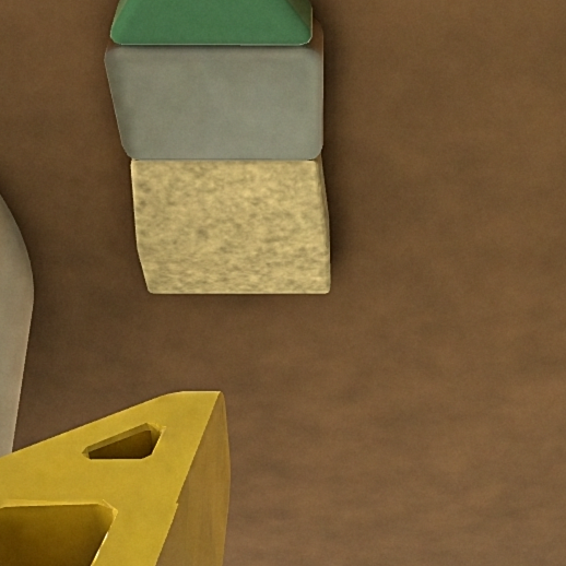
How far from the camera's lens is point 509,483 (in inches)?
11.94

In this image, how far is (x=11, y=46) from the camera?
0.556 feet

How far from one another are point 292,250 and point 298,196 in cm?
1.7

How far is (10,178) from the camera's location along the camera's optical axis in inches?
7.77

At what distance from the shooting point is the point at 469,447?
0.28 metres

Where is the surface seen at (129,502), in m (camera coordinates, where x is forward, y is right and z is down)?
(0.065, -0.011, 0.015)

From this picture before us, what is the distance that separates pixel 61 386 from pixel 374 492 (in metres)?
0.12

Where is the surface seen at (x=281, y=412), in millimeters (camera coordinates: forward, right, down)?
(271, 0, 39)

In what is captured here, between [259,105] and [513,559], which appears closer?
[259,105]

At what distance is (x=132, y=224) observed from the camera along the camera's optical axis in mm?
208

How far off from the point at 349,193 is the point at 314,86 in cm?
4.2

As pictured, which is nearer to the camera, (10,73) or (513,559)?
(10,73)

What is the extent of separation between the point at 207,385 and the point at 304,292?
0.06 metres

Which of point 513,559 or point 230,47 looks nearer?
point 230,47

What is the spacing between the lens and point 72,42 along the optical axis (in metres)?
0.17

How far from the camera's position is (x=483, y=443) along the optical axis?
283mm

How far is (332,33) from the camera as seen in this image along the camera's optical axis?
165 millimetres
